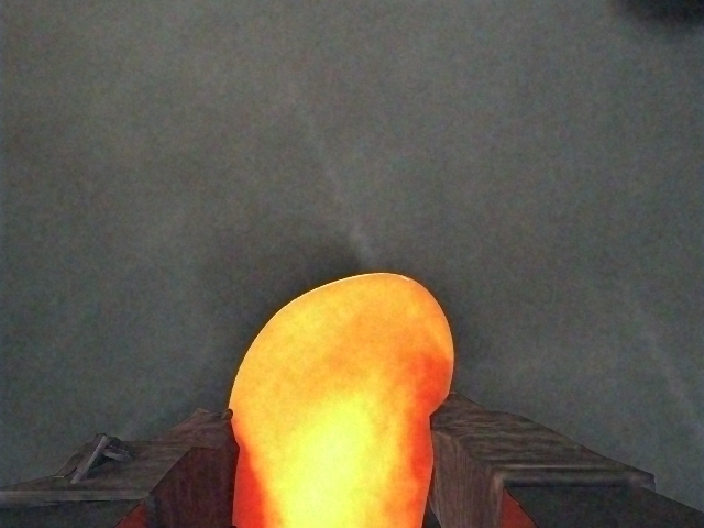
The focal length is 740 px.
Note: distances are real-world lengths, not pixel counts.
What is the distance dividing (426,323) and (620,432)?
4.8 cm

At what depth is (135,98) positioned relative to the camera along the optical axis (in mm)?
92

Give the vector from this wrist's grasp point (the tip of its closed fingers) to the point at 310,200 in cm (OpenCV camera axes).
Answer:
(-0.4, -2.7, 0.9)

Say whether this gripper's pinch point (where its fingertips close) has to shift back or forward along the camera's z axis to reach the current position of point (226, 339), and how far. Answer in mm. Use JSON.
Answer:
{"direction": "forward", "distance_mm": 18}

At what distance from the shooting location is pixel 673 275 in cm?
10.1

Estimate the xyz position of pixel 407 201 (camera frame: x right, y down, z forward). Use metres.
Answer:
(0.007, -0.008, 0.097)

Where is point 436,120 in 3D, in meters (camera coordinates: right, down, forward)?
(0.011, -0.018, 0.093)

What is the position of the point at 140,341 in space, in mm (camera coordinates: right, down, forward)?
(-30, 11, 106)

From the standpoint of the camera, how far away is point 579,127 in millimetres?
93

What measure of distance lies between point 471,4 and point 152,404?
71mm

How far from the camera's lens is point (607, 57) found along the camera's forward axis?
89 mm

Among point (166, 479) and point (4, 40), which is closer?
point (166, 479)

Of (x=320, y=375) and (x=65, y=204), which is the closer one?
(x=320, y=375)

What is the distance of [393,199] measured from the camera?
0.097 metres

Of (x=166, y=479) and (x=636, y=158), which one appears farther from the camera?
(x=636, y=158)

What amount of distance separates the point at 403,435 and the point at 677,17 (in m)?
0.058

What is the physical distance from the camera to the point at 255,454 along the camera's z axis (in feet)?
0.263

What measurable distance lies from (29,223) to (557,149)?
7.0cm

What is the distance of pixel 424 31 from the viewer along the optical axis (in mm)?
89

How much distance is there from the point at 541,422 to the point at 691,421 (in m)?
0.022

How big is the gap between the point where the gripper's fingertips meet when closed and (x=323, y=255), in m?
0.024

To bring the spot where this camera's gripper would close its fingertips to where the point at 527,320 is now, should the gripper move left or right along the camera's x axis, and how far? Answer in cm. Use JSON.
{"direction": "right", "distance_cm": 2.6}

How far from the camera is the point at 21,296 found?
0.104 meters

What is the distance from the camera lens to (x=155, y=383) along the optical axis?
4.29 inches
